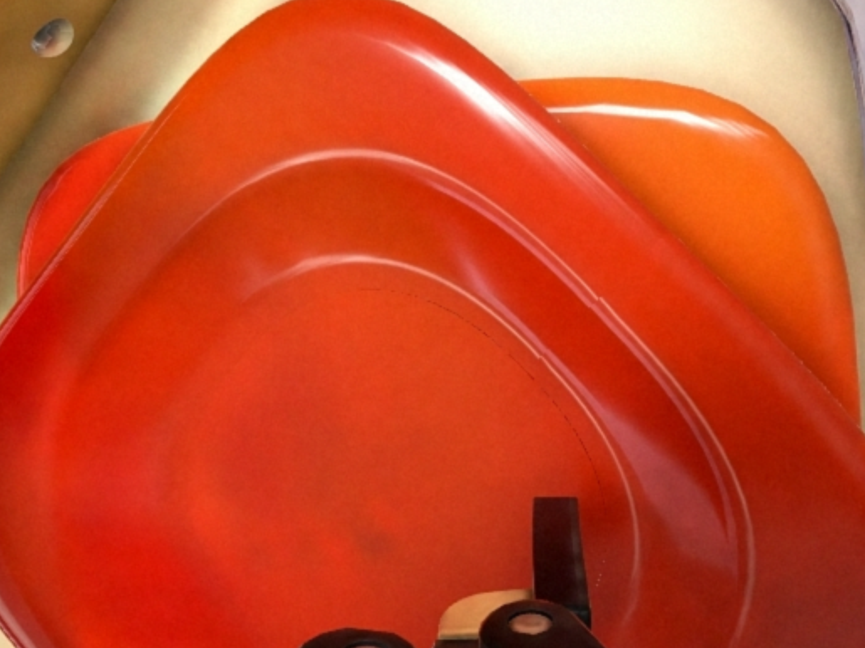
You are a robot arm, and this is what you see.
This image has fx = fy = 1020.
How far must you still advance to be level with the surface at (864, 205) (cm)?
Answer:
About 0.7 cm.
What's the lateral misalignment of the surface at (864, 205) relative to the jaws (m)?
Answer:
It's 0.016 m right.
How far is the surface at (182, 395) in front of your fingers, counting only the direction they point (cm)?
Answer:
Looks like 2.9 cm.
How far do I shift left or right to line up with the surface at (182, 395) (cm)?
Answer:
10.4 cm left.
